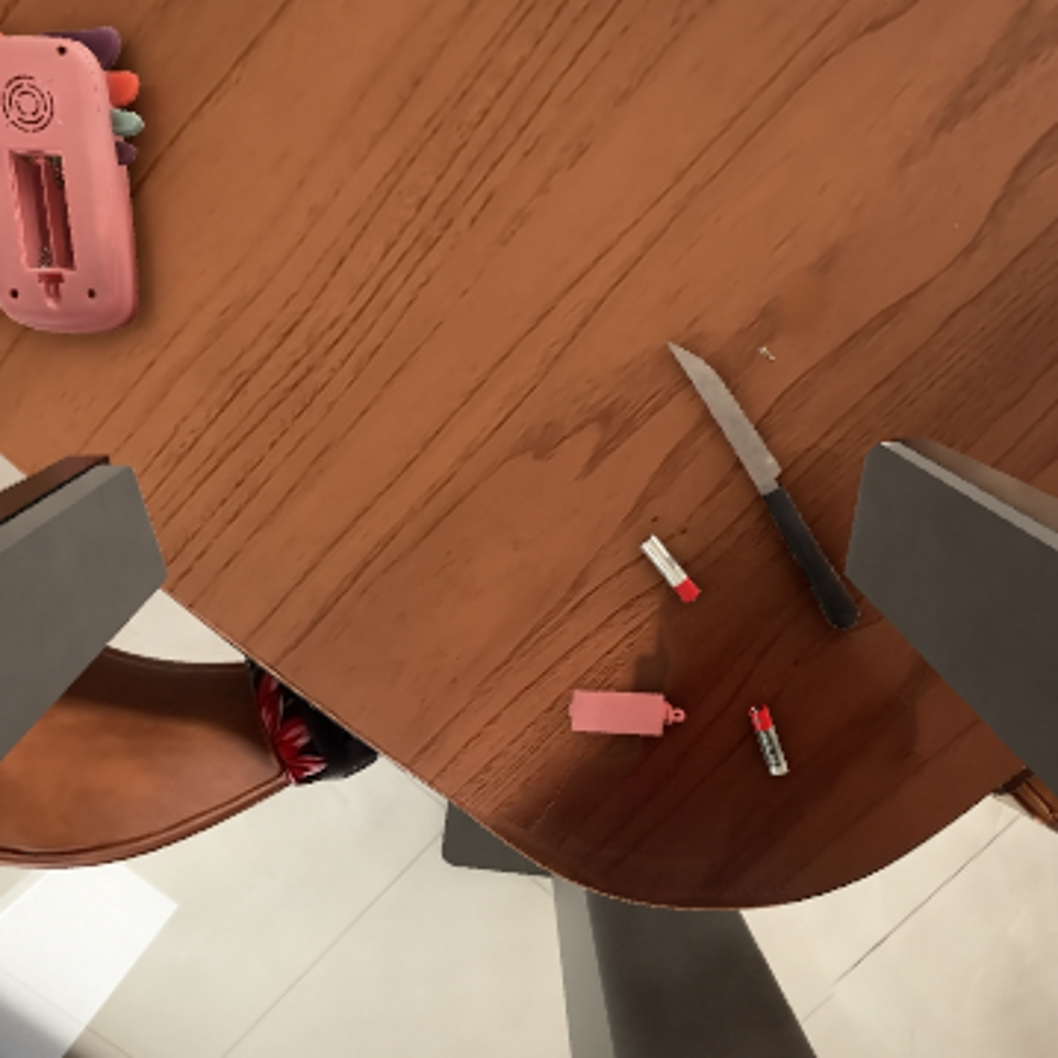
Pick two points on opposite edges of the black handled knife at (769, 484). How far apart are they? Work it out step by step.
Physical span ≈ 18.0 cm
Edge pixels: (693, 353), (851, 626)
Span in pixels = √((851 − 693)² + (626 − 353)²) = 315 px
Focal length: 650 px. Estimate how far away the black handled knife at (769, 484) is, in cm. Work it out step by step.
Distance = focal length × physical span / span in pixels = 650 × 18.0 / 315 = 37.1 cm
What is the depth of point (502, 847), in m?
1.171
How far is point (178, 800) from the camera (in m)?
0.377
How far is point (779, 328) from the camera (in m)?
0.355
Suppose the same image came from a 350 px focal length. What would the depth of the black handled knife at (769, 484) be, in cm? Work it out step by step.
Distance = focal length × physical span / span in pixels = 350 × 18.0 / 315 = 20.0 cm
